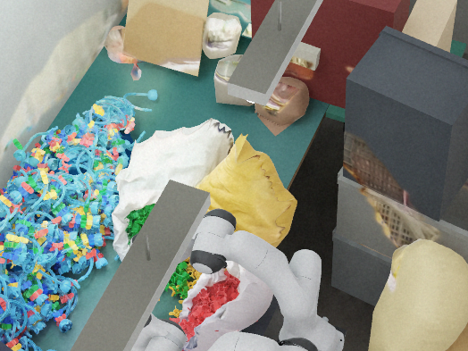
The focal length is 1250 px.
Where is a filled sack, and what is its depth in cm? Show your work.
Pixel: (414, 305)
Opposite edges: (380, 294), (466, 324)
Apparent span = sqrt((466 - 380)^2 + (324 - 294)^2) = 91 px
True span ≈ 34.6 cm
Depth = focal length * true span / apparent span = 1250 * 34.6 / 91 = 475.3 cm
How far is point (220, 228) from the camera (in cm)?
396.9
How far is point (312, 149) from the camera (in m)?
6.059
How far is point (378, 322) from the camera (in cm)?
482.6
